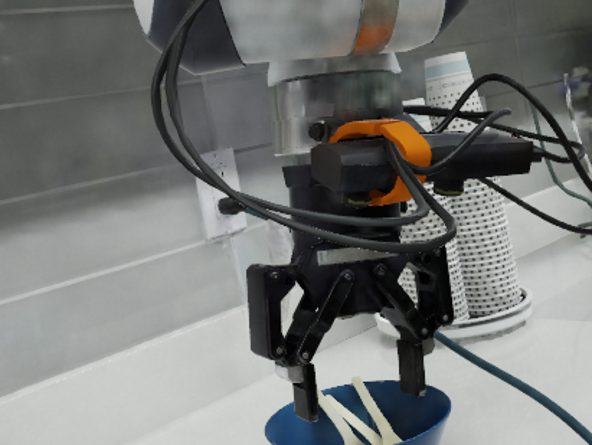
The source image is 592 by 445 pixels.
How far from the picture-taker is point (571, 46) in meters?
1.831

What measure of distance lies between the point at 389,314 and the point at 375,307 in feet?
0.081

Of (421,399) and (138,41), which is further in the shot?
(138,41)

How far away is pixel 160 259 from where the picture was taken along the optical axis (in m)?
1.068

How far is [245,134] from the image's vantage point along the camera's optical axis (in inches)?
46.26

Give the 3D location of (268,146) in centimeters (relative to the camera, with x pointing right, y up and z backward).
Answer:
(-3.9, 10.9, -120.4)

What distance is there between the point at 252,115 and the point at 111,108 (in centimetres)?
23.0

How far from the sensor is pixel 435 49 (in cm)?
149.1

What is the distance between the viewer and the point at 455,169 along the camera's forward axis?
486mm

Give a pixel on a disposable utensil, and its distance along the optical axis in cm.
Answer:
(340, 408), 85.1 cm

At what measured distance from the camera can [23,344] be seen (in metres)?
0.935

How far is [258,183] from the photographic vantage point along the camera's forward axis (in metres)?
1.189

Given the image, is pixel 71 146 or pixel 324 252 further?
pixel 71 146

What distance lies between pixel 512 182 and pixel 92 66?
3.047ft

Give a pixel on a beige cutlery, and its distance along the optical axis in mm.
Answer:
(368,399), 850 mm

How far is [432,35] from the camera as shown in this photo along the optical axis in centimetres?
46.5

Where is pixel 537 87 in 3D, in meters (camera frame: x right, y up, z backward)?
(0.489, 0.274, -1.730)

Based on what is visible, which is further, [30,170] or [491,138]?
[30,170]

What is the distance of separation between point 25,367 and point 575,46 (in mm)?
1390
